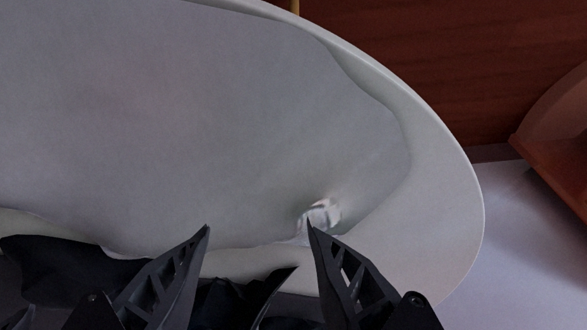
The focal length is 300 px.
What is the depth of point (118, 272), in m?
0.348
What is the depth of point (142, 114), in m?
0.201
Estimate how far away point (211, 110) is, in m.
0.200
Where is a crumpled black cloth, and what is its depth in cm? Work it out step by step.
Position in the image: (233, 322)
Edges: (211, 284), (262, 317)
Size in pixels = √((262 - 211)² + (317 - 284)²) = 61 px
Physical size ≈ 7.9 cm
Depth = focal length · physical size / size in pixels = 300 · 7.9 / 61 = 38.9 cm
